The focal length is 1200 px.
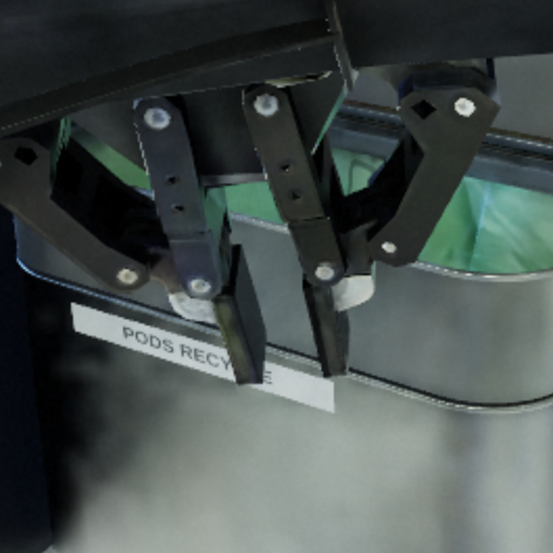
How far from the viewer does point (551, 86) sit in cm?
45.8

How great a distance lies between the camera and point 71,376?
1.609ft

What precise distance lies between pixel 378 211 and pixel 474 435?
109mm

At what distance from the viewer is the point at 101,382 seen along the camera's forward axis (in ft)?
1.580

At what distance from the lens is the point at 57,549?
548 mm

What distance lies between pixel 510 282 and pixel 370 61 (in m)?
0.198

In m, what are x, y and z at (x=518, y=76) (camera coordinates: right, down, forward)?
(0.095, -0.079, 0.465)

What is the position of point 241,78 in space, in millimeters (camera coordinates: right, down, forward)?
(-5, -30, 180)

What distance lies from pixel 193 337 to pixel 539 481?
134mm

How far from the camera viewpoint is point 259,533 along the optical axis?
46.2 cm

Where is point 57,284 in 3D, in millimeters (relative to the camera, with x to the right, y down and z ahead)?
(-84, 3, 473)

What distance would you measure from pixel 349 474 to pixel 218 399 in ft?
0.190

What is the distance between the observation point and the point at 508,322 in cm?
36.9

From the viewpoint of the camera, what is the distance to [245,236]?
409 mm

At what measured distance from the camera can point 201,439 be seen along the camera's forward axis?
1.511 feet

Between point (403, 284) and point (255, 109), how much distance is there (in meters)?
0.118

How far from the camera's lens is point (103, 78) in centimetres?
15.8
